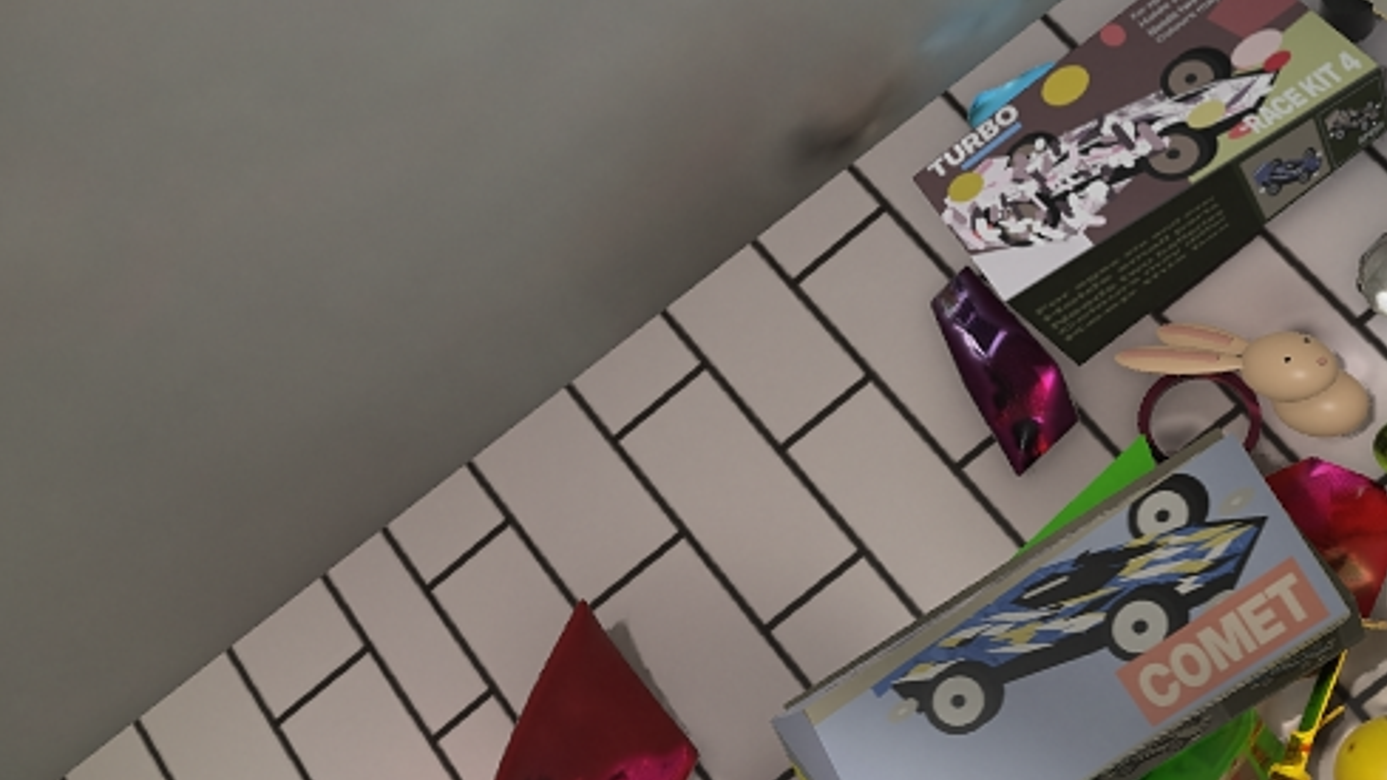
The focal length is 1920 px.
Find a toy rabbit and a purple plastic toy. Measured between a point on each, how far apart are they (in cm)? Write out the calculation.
Toy rabbit: pixel (1300, 392), depth: about 100.5 cm
Purple plastic toy: pixel (996, 370), depth: about 108.8 cm
Offset across the image: about 13.8 cm
Depth offset = 108.8 - 100.5 = 8.3 cm
Straight-line distance = sqrt(offset across the image^2 + depth offset^2) = sqrt(13.8^2 + 8.3^2) = 16.1 cm
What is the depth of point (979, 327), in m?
1.097
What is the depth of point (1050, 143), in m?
1.087
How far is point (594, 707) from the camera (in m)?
1.039
